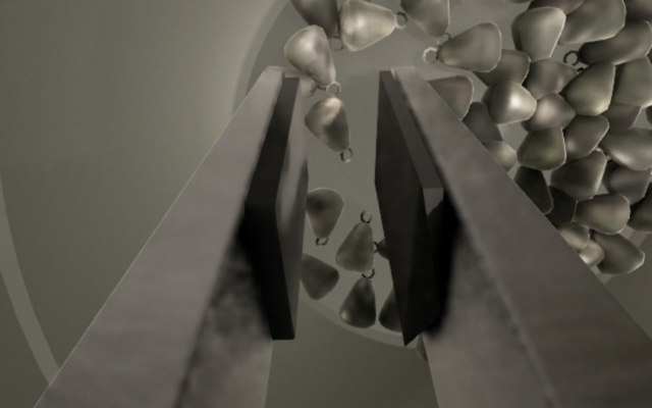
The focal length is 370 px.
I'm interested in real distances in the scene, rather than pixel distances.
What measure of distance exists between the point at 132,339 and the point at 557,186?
0.272 feet

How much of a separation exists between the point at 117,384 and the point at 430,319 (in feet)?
0.100

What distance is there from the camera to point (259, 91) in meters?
0.060

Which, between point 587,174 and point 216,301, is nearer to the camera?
point 216,301

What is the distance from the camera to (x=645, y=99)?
0.226 ft

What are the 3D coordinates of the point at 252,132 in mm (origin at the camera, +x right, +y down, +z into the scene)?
(-10, -9, 47)

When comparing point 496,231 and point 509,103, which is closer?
point 496,231

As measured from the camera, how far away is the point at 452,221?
35 millimetres

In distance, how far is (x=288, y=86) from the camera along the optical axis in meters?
0.064

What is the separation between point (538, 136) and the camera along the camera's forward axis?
73 millimetres

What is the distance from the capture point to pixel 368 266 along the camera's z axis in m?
0.080

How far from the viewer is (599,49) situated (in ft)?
0.232

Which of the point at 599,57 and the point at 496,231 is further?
the point at 599,57

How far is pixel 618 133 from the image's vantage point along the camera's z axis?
0.074 m

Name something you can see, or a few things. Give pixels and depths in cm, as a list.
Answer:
- sinker (325, 211): 7.6 cm

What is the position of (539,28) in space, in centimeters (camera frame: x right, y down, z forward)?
(3.9, -3.2, 6.6)

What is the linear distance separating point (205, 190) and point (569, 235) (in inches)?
2.97

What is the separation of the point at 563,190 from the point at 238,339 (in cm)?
7.4
